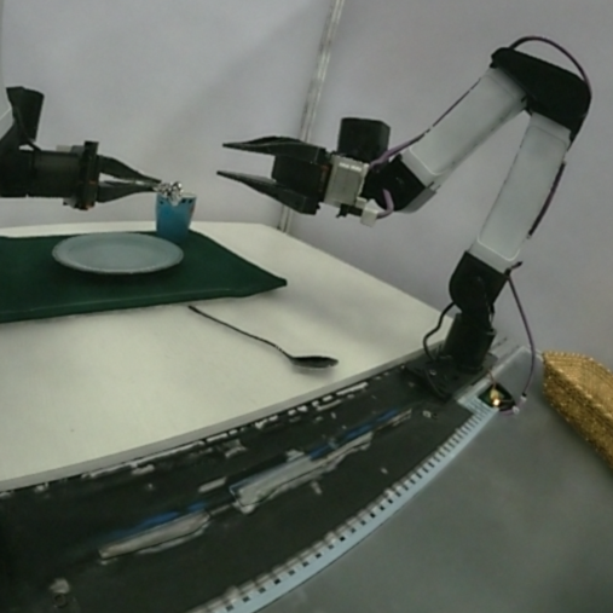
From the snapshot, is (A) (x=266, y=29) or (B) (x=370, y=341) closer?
(B) (x=370, y=341)

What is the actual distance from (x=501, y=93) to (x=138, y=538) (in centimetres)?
53.0

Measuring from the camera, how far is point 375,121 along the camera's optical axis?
425 mm

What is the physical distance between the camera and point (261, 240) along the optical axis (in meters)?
0.881

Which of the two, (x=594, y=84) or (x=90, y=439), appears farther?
(x=594, y=84)

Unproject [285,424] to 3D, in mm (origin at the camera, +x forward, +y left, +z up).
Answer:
(289, 17, -100)

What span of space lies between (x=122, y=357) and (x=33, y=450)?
0.142 m

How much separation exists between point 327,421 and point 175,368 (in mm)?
153

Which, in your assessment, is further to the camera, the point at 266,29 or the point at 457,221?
the point at 266,29

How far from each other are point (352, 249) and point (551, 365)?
644mm

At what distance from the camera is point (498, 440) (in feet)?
1.071

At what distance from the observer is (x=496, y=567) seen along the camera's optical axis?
18.0 cm

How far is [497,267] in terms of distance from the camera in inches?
14.68

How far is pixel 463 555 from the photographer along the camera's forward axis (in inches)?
7.50

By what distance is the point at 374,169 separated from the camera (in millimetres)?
424

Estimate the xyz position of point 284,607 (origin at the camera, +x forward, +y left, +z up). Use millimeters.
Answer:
(143, 11, -163)

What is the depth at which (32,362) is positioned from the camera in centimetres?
26.4
